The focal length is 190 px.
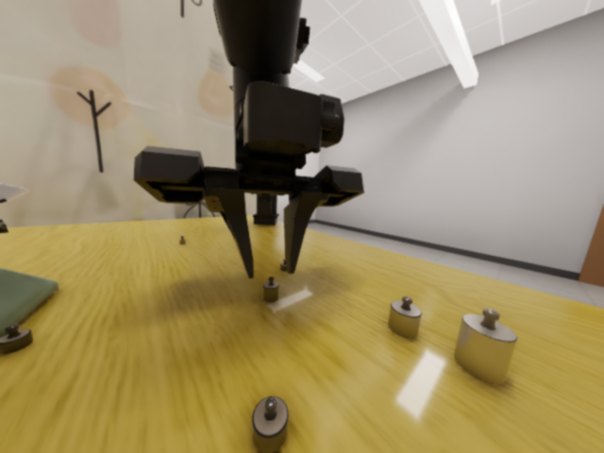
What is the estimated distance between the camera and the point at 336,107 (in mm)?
135

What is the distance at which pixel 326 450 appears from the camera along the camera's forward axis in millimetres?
75

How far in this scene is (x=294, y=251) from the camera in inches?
6.91

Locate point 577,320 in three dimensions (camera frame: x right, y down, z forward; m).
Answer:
(0.239, 0.082, 0.168)

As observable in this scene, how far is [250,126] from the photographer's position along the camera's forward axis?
11.1 centimetres

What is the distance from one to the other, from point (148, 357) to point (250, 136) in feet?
0.459

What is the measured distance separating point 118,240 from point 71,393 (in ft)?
1.036

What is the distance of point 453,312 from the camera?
0.555 ft

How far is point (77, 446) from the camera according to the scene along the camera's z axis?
72mm

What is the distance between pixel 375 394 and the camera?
0.097 metres

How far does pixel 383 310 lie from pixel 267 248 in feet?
0.673

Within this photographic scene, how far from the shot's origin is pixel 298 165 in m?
0.171

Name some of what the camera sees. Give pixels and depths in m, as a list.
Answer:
- small metal weight [9, 343]: 0.107 m
- medium silver weight [407, 320]: 0.133 m
- large silver weight [488, 355]: 0.104 m

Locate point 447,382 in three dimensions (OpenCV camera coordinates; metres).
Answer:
(0.079, 0.085, 0.105)

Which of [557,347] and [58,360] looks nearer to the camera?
[58,360]

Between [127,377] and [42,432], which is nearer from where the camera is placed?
[42,432]

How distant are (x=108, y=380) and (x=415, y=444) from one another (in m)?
0.144

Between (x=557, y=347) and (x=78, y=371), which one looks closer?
(x=78, y=371)
